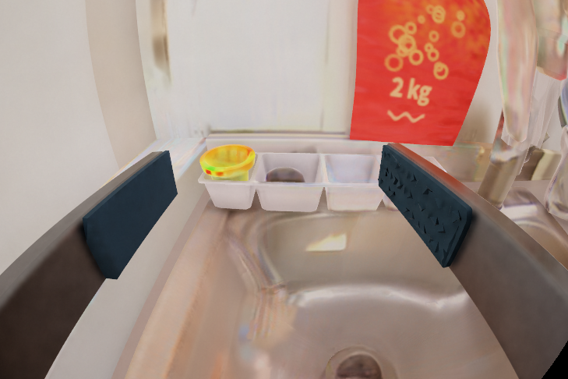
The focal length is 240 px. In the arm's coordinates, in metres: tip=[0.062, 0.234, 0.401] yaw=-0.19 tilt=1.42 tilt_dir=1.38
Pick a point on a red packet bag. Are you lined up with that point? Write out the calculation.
Red packet bag: pixel (408, 30)
Where the gripper would land, going straight down: (281, 364)
Error right in the image ≈ 0.149 m
Error up in the image ≈ 0.168 m
Image right, in the arm's axes = (cos(yaw), sin(yaw)) = (cos(-0.19), sin(-0.19)) = (0.982, -0.189)
Image up, in the arm's axes = (-sin(yaw), cos(yaw)) = (0.189, 0.982)
Move = error right * image right + error up * image up = 0.149 * (0.982, -0.189) + 0.168 * (0.189, 0.982) = (0.178, 0.137) m
New position = tip + move = (0.062, 0.234) + (0.178, 0.137) = (0.240, 0.371) m
Distance to move = sqrt(0.178^2 + 0.137^2) = 0.225 m
Lined up (within 0.02 m)? 0.225 >= 0.02, so no
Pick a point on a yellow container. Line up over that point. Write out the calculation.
Yellow container: pixel (232, 158)
Where the gripper would land, going straight down: (281, 364)
Error right in the image ≈ -0.056 m
Error up in the image ≈ 0.178 m
Image right, in the arm's axes = (cos(yaw), sin(yaw)) = (cos(-0.19), sin(-0.19)) = (0.982, -0.189)
Image up, in the arm's axes = (-sin(yaw), cos(yaw)) = (0.189, 0.982)
Move = error right * image right + error up * image up = -0.056 * (0.982, -0.189) + 0.178 * (0.189, 0.982) = (-0.021, 0.185) m
New position = tip + move = (0.062, 0.234) + (-0.021, 0.185) = (0.041, 0.419) m
Distance to move = sqrt((-0.021)^2 + 0.185^2) = 0.186 m
Lined up to begin with (within 0.02 m)? 0.186 >= 0.02, so no
